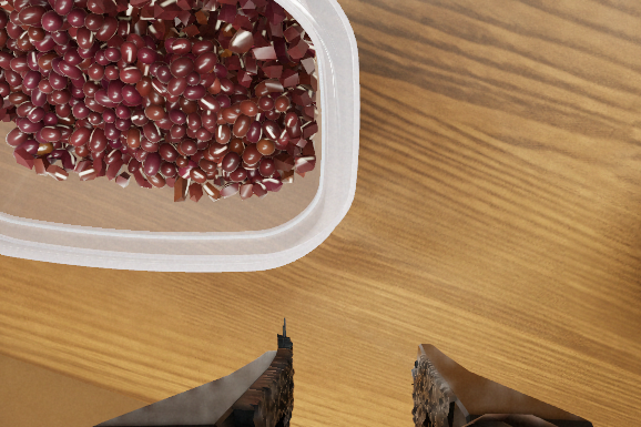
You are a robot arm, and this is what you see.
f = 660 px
Q: Is the gripper more to the left than pixel 140,69 is?
Options: Yes | No
A: No
Q: Is the gripper more to the left than pixel 579,109 is?
Options: Yes | No
A: Yes
Q: What is the separation between the fingertips and pixel 360,258?
Options: 15cm | 8cm
A: 15cm
Q: In the wrist camera, up or down from the end effector centerline, how far is pixel 140,69?
Options: up 7cm | down 7cm
A: up 7cm
Q: Give the up/down error between the gripper's forward axis and pixel 579,109, measured in the wrist camera view.
Options: up 5cm | down 5cm
A: up 5cm
